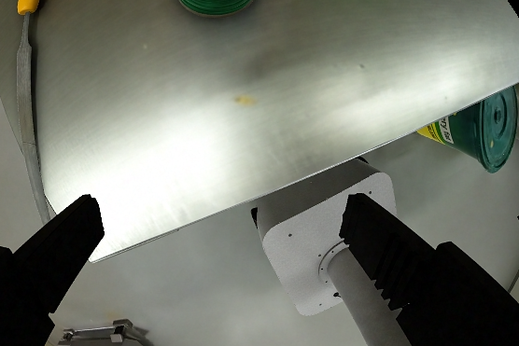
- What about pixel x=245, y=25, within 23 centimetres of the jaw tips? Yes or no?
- Yes
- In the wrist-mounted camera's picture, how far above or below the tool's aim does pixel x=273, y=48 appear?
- Nudge it 7.2 centimetres up.
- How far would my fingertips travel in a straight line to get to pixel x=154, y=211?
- 12.5 centimetres from the fingertips.
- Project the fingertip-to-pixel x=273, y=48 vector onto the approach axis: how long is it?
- 10.2 centimetres ahead.
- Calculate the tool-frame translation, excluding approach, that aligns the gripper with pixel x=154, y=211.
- Move 5.5 centimetres to the left and 5.0 centimetres down.
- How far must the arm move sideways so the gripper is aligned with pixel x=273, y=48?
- Around 3.6 centimetres to the right.
